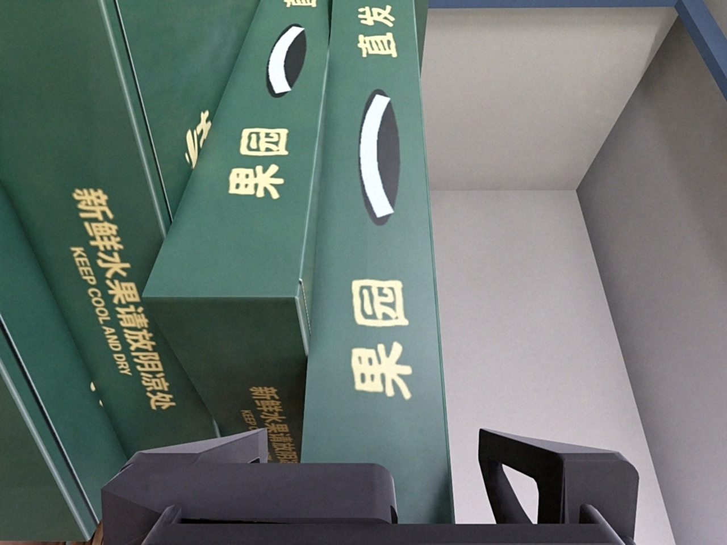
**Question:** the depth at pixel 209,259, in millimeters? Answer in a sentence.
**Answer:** Seen from the camera, pixel 209,259 lies at a depth of 210 millimeters.

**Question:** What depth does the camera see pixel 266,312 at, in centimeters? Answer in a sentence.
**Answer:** Pixel 266,312 has a depth from the camera of 20.4 centimeters.

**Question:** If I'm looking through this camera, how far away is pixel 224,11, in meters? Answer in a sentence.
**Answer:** Measured from the camera, pixel 224,11 is 0.307 meters away.

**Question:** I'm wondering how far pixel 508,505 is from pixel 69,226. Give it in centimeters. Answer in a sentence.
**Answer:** The distance separating pixel 69,226 and pixel 508,505 is roughly 22.1 centimeters.

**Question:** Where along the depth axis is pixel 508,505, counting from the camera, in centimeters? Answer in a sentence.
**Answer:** The camera is separated from pixel 508,505 by 17.0 centimeters.

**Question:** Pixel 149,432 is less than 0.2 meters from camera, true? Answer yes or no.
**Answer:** No

